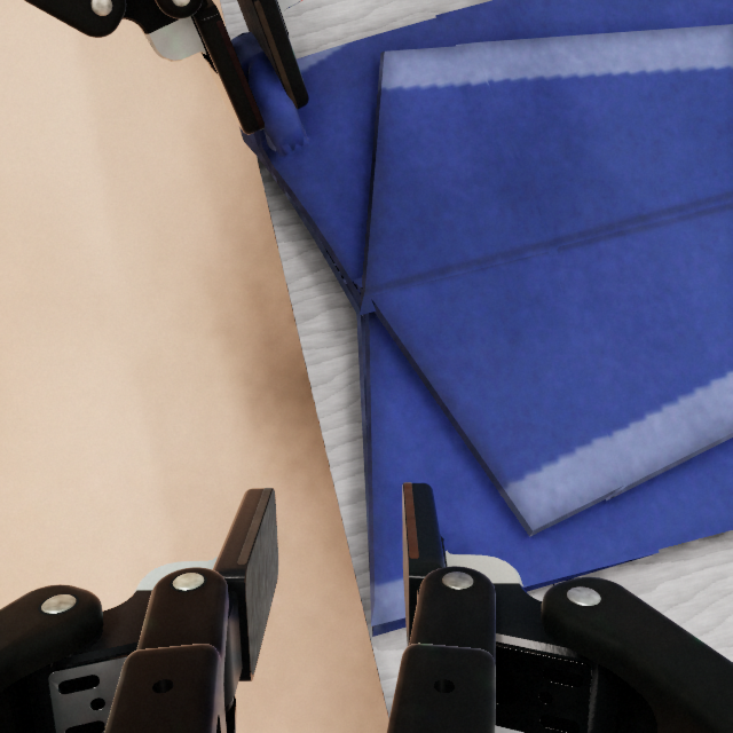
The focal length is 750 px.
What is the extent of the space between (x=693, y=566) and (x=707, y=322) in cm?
6.6

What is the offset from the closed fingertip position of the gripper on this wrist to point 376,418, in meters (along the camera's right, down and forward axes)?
(0.009, -0.021, 0.040)

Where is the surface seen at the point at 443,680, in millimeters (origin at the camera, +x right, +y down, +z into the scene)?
(9, 38, 89)

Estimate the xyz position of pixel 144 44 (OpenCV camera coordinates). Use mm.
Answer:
(-99, -143, 332)

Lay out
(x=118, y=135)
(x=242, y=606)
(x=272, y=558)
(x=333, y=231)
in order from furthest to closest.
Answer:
(x=118, y=135) → (x=333, y=231) → (x=272, y=558) → (x=242, y=606)

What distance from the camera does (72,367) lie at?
0.979 feet

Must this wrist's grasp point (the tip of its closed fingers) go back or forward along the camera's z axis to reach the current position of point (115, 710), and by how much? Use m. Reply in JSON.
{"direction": "back", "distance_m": 0.079}

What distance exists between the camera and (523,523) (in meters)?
0.194

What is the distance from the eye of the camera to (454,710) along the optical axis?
8.4 cm

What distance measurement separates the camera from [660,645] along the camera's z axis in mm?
99

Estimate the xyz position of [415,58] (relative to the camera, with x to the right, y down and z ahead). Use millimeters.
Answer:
(15, -93, 226)

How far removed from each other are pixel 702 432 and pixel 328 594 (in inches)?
5.74

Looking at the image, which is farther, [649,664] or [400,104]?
[400,104]

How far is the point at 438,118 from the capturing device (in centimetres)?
22.0

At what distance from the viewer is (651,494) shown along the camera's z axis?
0.198 metres

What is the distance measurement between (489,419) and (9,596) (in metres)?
0.197

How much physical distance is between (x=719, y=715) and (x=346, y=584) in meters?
0.200

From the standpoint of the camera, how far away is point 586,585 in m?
0.114

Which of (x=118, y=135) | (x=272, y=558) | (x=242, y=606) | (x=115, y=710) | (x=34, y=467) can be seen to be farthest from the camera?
(x=118, y=135)

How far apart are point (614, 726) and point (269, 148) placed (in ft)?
0.578

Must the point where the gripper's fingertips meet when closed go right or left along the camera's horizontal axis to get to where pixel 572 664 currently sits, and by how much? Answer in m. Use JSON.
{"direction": "right", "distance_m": 0.035}

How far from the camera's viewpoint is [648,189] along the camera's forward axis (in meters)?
0.214

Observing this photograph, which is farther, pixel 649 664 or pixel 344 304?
pixel 344 304

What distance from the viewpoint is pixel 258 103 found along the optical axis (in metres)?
0.213

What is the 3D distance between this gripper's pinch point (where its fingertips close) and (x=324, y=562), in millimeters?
121

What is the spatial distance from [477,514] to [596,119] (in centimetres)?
12.0

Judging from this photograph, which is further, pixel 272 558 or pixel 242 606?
pixel 272 558
